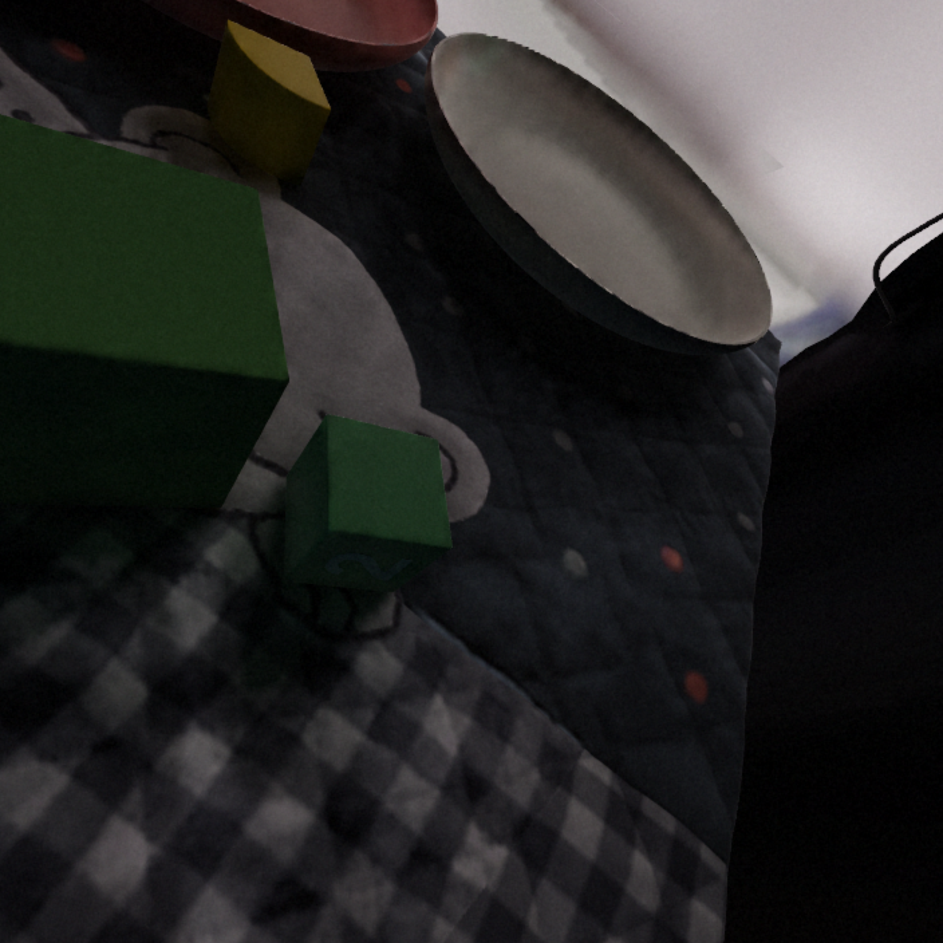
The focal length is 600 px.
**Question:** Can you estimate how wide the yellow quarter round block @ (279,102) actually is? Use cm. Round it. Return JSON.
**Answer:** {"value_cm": 4}

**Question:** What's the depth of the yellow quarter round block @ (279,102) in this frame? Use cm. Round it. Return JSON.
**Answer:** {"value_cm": 19}

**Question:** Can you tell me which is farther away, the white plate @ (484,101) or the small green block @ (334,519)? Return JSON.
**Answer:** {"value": "white plate"}

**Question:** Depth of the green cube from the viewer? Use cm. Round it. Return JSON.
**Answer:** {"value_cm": 9}

